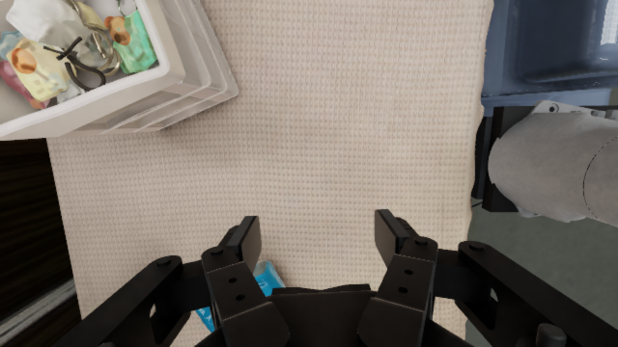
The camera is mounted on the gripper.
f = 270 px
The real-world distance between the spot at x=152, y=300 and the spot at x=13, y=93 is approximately 29 centimetres.
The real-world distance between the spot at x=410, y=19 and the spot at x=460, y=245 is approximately 42 centimetres.
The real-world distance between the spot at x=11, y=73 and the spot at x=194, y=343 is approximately 51 centimetres.
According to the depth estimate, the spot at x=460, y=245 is 10 centimetres from the camera.
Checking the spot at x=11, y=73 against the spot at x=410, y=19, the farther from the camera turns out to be the spot at x=410, y=19.
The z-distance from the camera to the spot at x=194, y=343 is 53 centimetres.
